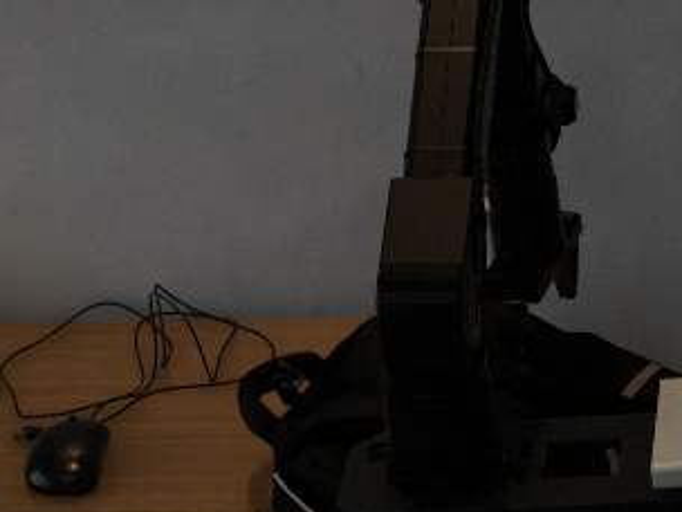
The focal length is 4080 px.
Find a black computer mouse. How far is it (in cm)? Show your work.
Position in the image: (81, 452)
Endpoints: (26, 455), (107, 455)
Apparent span = 107 - 26 = 81 px
Actual span ≈ 6.8 cm
Distance = focal length * actual span / apparent span = 4080 * 6.8 / 81 = 342.5 cm
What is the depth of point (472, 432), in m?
2.969
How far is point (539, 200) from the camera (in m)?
3.312
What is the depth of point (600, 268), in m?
3.654
